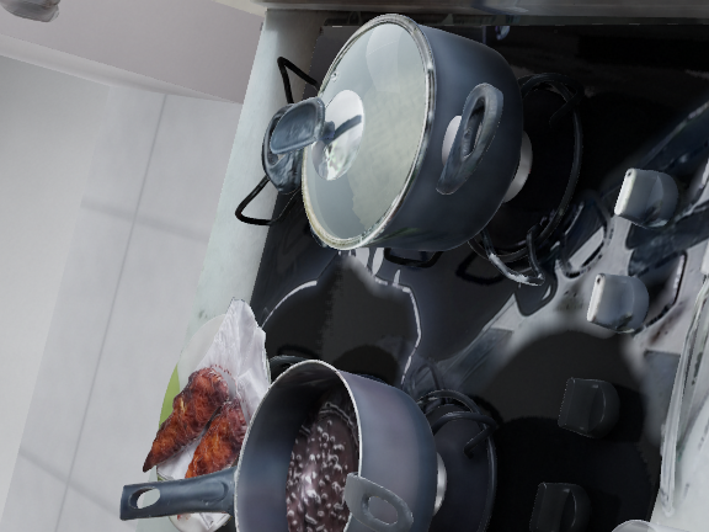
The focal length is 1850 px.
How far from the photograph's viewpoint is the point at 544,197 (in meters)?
1.340

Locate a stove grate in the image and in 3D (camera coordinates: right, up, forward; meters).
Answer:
(497, 260), at (0.100, 0.004, 1.290)

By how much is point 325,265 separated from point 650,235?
40.9cm

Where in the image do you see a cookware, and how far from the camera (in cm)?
[363, 113], 127.7 cm

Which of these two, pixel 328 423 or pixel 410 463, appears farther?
pixel 328 423

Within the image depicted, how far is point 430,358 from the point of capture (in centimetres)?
143.0

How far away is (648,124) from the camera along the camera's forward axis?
127.2 cm

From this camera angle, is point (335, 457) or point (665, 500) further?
point (335, 457)

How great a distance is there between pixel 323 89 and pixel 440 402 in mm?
253

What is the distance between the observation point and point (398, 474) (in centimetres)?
125.9

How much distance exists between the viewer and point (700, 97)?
123.3cm

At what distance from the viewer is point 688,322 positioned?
1.199 metres

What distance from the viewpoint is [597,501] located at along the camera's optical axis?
123.6 cm

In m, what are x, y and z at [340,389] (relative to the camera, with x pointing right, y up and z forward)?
(-0.010, -0.091, 1.353)

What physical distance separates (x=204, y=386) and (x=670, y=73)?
0.507 metres

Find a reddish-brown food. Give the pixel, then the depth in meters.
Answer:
(174, 429), 1.588 meters

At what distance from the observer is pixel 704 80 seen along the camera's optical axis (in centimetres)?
123.4

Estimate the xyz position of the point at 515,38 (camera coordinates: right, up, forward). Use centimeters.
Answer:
(12.4, 17.5, 142.4)

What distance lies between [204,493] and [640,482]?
0.365m
